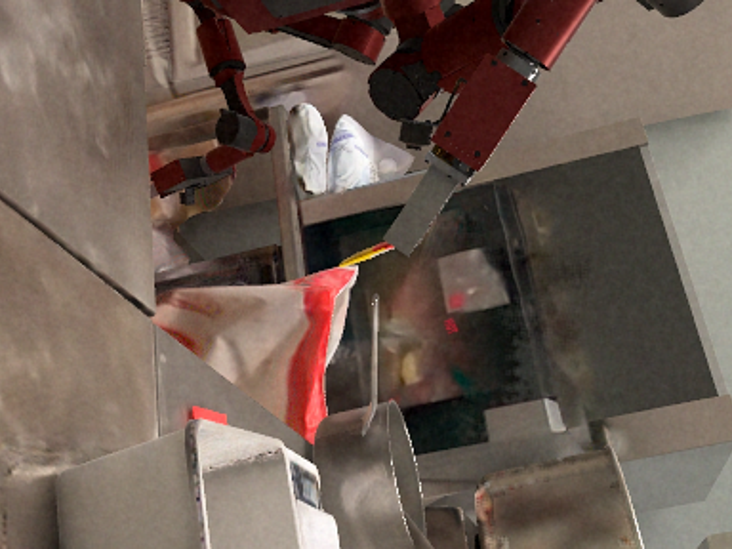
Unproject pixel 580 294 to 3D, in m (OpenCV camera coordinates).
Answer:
(0.415, 0.039, 1.780)

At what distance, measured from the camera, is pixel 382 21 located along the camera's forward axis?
1528 mm

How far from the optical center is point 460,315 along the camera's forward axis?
1820 millimetres

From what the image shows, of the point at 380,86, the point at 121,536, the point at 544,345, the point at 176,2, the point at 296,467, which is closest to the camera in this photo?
the point at 121,536

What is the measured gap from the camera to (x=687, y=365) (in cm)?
168.0

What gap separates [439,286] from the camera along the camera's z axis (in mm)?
1855

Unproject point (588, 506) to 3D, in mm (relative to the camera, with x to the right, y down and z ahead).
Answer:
(246, 256, 1018)

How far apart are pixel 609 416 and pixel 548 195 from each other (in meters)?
0.472

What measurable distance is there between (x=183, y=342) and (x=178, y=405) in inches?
39.42

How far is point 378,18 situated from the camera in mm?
1509

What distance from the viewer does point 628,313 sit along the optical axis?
1743mm

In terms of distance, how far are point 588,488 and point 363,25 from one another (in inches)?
33.52

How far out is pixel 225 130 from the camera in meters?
1.636

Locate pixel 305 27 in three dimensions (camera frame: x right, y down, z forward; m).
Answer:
(-0.103, -0.424, 1.581)

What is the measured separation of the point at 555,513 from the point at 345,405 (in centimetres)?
81.9

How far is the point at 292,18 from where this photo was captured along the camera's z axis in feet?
4.304

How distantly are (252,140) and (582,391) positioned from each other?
761 mm

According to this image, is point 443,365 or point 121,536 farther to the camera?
point 443,365

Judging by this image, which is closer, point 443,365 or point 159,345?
point 159,345

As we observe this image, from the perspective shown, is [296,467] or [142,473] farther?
[296,467]

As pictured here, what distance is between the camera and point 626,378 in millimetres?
1696

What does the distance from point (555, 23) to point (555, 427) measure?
1.119m

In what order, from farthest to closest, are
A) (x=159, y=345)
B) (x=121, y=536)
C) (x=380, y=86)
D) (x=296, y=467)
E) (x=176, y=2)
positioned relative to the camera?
1. (x=176, y=2)
2. (x=380, y=86)
3. (x=296, y=467)
4. (x=159, y=345)
5. (x=121, y=536)
